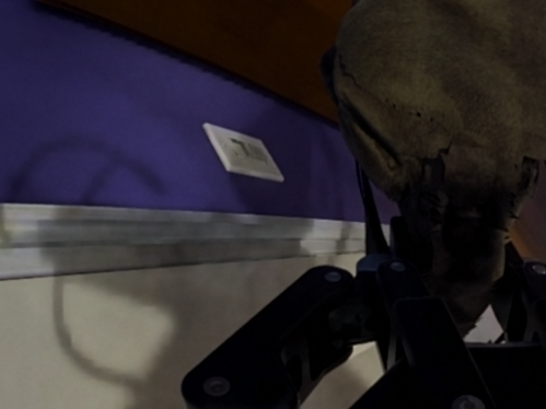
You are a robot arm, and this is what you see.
How far is the brown hat at (428, 110) to the dimmer at (234, 162)?
A) 17.4 inches
B) 11.2 inches
Answer:
A
Are the camera and point (409, 405) separated by more than 1 inch?
A) Yes
B) No
Answer:
A
Quick one: the brown hat at (428, 110) nearer the lens than the dimmer at (234, 162)?
A) Yes
B) No
Answer:
A
Which of point (26, 94) and point (462, 101) is the camera farther from?
A) point (462, 101)
B) point (26, 94)
Answer:
B
